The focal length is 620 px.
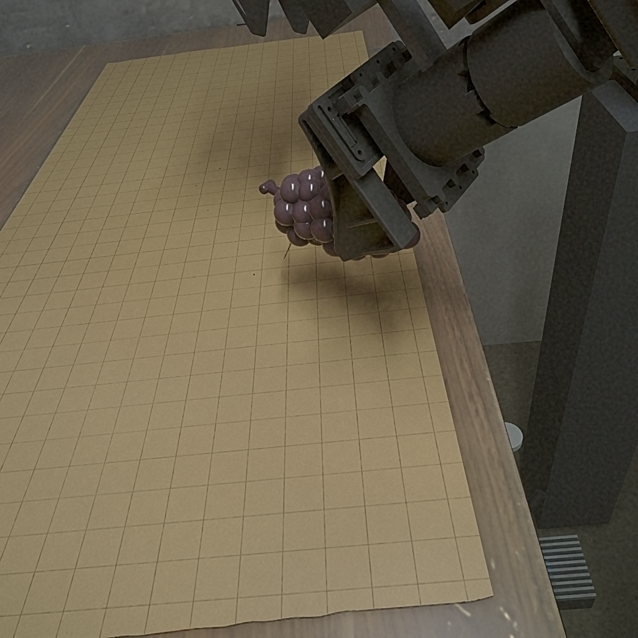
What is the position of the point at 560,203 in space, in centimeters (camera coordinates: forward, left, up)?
(139.0, -53.9, 25.8)

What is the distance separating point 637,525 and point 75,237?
1.19 meters

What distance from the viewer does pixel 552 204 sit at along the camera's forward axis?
139.2 cm

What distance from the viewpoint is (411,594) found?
1.119 ft

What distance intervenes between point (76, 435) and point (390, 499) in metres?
0.23

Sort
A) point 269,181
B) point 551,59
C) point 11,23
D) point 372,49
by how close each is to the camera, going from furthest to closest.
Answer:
1. point 11,23
2. point 372,49
3. point 269,181
4. point 551,59

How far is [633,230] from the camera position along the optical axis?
782 mm

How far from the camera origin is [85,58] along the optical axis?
111.5cm

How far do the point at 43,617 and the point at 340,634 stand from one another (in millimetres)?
171

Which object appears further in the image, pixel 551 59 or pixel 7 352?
pixel 7 352

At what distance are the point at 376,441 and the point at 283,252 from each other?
240 millimetres

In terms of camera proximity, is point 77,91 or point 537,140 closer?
point 77,91

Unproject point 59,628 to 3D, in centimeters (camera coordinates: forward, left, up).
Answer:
(35.0, 14.6, -17.5)

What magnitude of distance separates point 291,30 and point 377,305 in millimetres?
762

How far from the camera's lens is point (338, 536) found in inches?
14.62

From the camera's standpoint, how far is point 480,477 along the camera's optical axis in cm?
39.2

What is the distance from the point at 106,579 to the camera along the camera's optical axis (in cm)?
36.9

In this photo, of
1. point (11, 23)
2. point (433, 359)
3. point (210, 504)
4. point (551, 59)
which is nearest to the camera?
point (551, 59)

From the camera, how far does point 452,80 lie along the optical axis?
32.8 centimetres

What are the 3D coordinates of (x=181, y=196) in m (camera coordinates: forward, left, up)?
(0.698, 0.154, 0.137)

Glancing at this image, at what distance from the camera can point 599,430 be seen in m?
1.05

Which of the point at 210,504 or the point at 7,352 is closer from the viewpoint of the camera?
the point at 210,504

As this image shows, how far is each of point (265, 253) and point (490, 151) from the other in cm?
87.5
